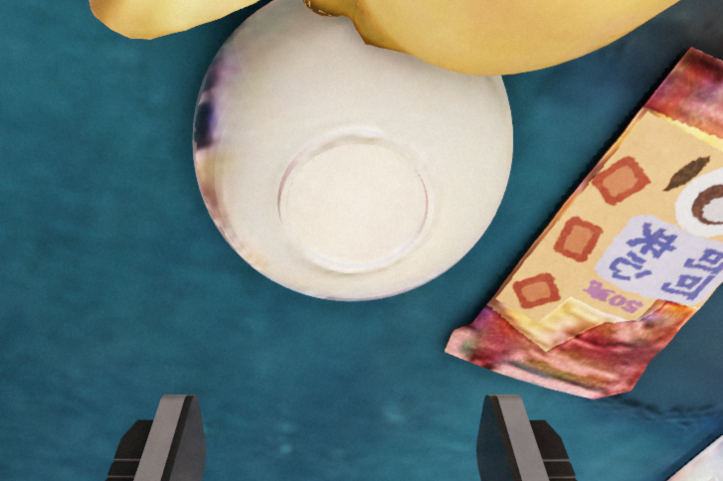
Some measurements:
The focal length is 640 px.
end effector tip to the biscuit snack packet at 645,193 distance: 170 millimetres
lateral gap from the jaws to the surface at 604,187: 103 millimetres right
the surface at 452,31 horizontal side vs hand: Right
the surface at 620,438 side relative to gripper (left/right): Right
